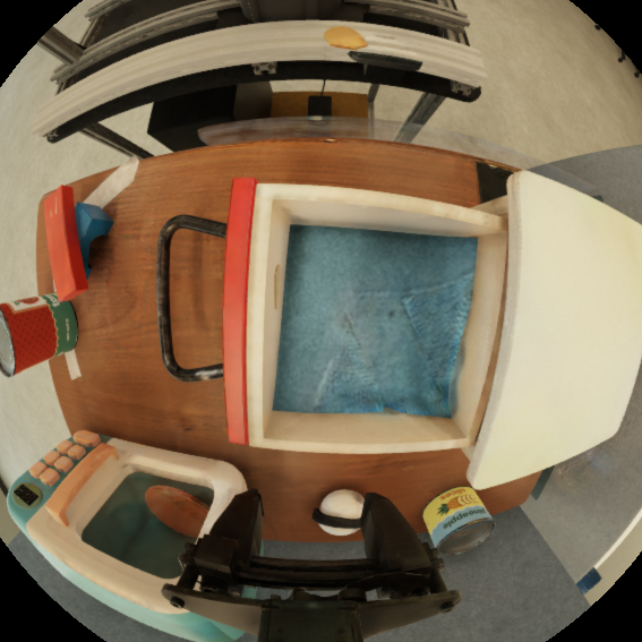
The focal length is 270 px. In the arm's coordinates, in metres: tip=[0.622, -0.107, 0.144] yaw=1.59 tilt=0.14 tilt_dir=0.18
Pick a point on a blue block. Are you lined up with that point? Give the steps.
Blue block: at (92, 223)
Where the gripper would land: (315, 413)
Gap right in the image ≈ -0.167 m
Gap up in the image ≈ 0.152 m
Image right, in the arm's axes = (cos(yaw), sin(yaw)) = (cos(1.59), sin(1.59)) = (-0.019, 1.000)
Image up, in the arm's axes = (-sin(yaw), cos(yaw)) = (-1.000, -0.019)
Move = gap right · image right + gap up · image up = -0.167 · (-0.019, 1.000) + 0.152 · (-1.000, -0.019) = (-0.149, -0.170) m
Goal = tip + move = (0.622, -0.107) + (-0.149, -0.170) = (0.473, -0.277) m
Length of the move = √((-0.149)² + (-0.170)²) = 0.226 m
Lined up (within 0.02 m)? 0.226 ≥ 0.02, so no
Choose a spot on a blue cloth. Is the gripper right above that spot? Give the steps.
Blue cloth: at (405, 301)
Where the gripper would land: (315, 413)
Gap right in the image ≈ 0.052 m
Gap up in the image ≈ 0.091 m
Image right, in the arm's axes = (cos(yaw), sin(yaw)) = (cos(1.59), sin(1.59)) = (-0.019, 1.000)
Image up, in the arm's axes = (-sin(yaw), cos(yaw)) = (-1.000, -0.019)
Move = gap right · image right + gap up · image up = 0.052 · (-0.019, 1.000) + 0.091 · (-1.000, -0.019) = (-0.092, 0.050) m
Goal = tip + move = (0.622, -0.107) + (-0.092, 0.050) = (0.530, -0.057) m
Length of the move = √((-0.092)² + 0.050²) = 0.105 m
Lined up (within 0.02 m)? 0.105 ≥ 0.02, so no
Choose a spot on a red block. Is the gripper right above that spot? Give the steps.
Red block: at (62, 220)
Where the gripper would land: (315, 413)
Gap right in the image ≈ -0.187 m
Gap up in the image ≈ 0.157 m
Image right, in the arm's axes = (cos(yaw), sin(yaw)) = (cos(1.59), sin(1.59)) = (-0.019, 1.000)
Image up, in the arm's axes = (-sin(yaw), cos(yaw)) = (-1.000, -0.019)
Move = gap right · image right + gap up · image up = -0.187 · (-0.019, 1.000) + 0.157 · (-1.000, -0.019) = (-0.153, -0.190) m
Goal = tip + move = (0.622, -0.107) + (-0.153, -0.190) = (0.469, -0.297) m
Length of the move = √((-0.153)² + (-0.190)²) = 0.244 m
Lined up (within 0.02 m)? 0.244 ≥ 0.02, so no
